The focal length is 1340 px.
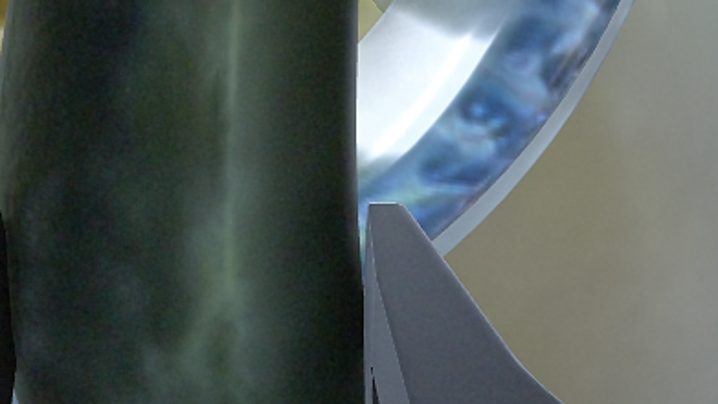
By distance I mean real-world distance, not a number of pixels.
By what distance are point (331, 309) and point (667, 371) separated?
11.14 inches

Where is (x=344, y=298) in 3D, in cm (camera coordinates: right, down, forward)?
(-0.1, 0.8, 11.5)

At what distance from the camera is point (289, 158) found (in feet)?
0.353

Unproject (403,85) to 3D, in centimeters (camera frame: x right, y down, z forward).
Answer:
(0.8, -2.2, 25.1)

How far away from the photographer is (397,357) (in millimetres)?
82

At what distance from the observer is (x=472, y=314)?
88mm

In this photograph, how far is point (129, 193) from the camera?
106 millimetres

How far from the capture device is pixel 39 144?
0.356 ft

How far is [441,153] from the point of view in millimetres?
247

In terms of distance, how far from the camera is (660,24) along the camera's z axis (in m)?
0.343

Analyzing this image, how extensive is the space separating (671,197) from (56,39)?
0.277m

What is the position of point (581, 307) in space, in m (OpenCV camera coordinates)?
(0.059, 0.028, 0.356)

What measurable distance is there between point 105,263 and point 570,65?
0.158 metres

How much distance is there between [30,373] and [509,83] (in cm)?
15.0

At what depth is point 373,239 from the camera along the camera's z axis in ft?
0.336

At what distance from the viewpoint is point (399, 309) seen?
0.089 metres
